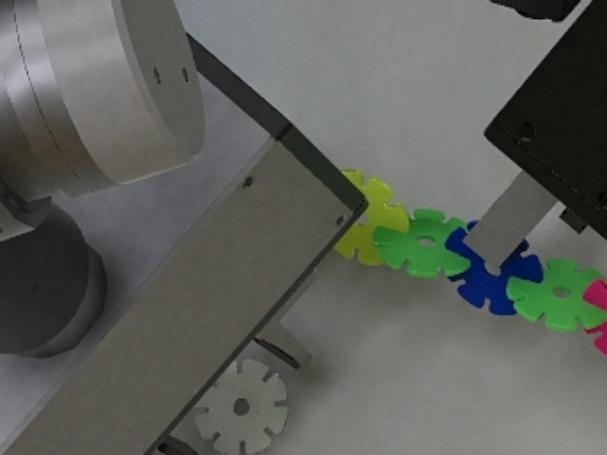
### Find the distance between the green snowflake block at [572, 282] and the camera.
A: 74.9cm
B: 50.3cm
A

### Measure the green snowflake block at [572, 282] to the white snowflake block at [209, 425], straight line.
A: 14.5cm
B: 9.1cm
A

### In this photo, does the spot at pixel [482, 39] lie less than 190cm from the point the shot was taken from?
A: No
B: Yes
B

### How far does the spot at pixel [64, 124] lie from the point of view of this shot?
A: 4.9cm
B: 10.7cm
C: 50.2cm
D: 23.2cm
C

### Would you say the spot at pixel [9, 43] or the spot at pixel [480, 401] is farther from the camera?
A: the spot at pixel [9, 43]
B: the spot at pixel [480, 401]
B

